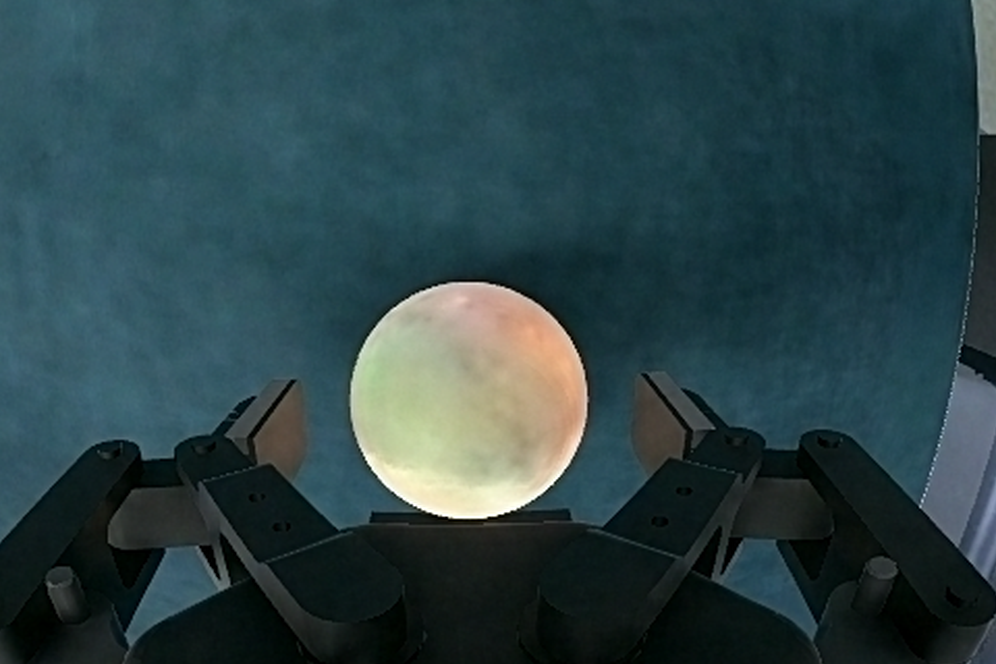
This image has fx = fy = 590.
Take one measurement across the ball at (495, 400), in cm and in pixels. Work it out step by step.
Actual size ≈ 5.8 cm
Edge pixels: (350, 400), (586, 400)
Size in the image = 586 − 350 = 236 px
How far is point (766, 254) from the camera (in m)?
0.178
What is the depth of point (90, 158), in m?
0.180
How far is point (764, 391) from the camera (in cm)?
18.5
